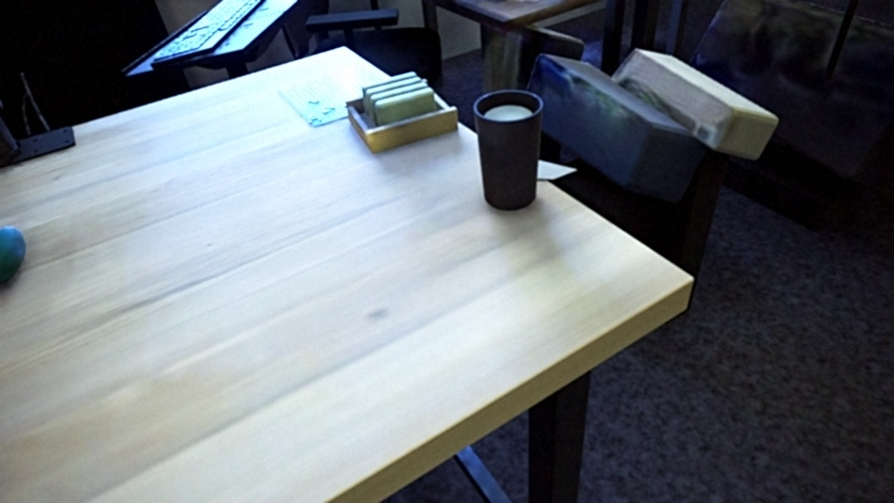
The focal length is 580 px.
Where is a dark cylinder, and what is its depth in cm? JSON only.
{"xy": [502, 163], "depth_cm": 56.3}
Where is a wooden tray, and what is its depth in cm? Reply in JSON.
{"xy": [391, 138], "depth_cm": 71.7}
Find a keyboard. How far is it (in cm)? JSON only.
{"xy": [226, 16], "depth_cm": 115.7}
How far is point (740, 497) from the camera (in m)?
1.20
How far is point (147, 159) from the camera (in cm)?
76.4
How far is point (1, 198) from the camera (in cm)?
71.7
